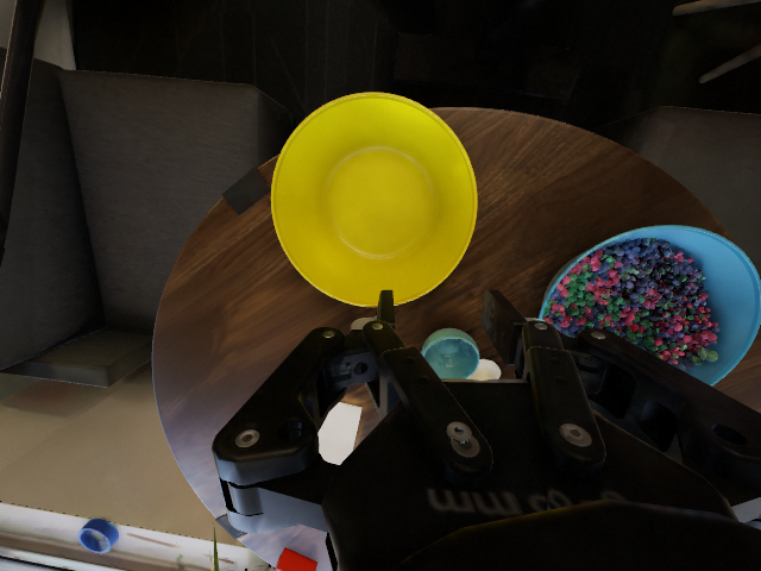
Compared with the jaws, is the yellow bowl @ [360, 224] on the left or the right? Answer: Left.
Tell me the end-effector-frame translation to the blue bowl @ [739, 311]. [centimeters] Answer: Right by 27.4 cm, down by 4.6 cm, forward by 8.5 cm.
What is the vertical displacement of the yellow bowl @ [360, 224] from the gripper axis in the gripper frame (centimeters)? Answer: Up by 1.0 cm.
How far from the tips of my gripper is the point at [489, 184] (centimeters)? Answer: 19.1 cm.
